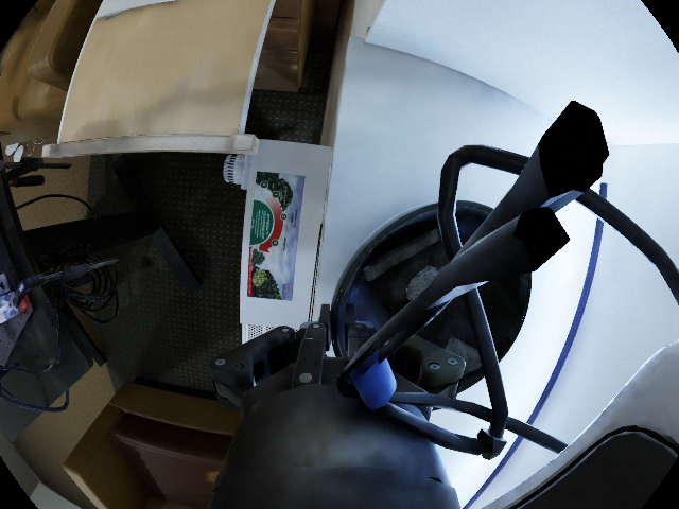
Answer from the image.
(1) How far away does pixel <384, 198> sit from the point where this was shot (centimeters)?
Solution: It's roughly 25.1 centimeters from the lens.
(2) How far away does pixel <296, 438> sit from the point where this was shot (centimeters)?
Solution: It's roughly 5.4 centimeters from the lens.
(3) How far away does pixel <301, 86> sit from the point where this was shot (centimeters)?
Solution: It's roughly 90.0 centimeters from the lens.
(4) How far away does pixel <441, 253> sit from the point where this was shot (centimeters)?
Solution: It's roughly 23.2 centimeters from the lens.
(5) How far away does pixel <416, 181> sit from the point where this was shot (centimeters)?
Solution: It's roughly 25.2 centimeters from the lens.
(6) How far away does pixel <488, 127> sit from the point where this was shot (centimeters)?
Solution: It's roughly 25.1 centimeters from the lens.
